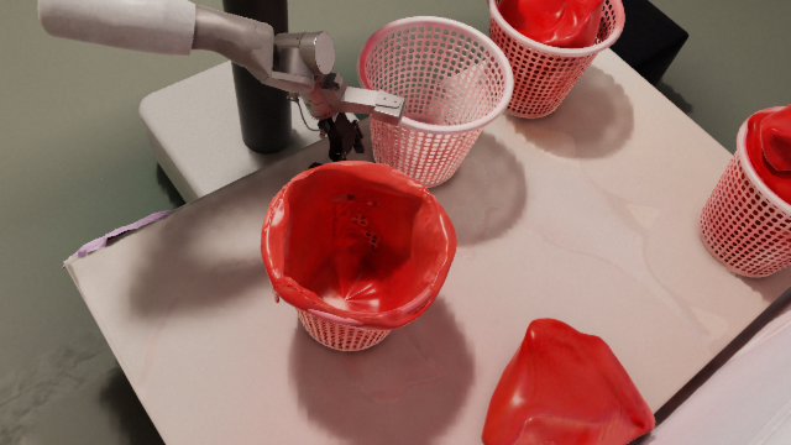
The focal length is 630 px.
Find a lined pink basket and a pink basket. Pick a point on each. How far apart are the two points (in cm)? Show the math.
Lined pink basket: at (315, 247), depth ≈ 118.3 cm
Pink basket: at (398, 146), depth ≈ 124.2 cm
Gap across the image ≈ 25.0 cm
Depth gap = 124.2 - 118.3 = 5.9 cm
Total distance = √(gap across the image² + depth gap²) = √(25.0² + 5.9²) = 25.7 cm
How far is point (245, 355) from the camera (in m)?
1.149
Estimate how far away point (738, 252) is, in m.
1.323
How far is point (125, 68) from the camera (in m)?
2.043
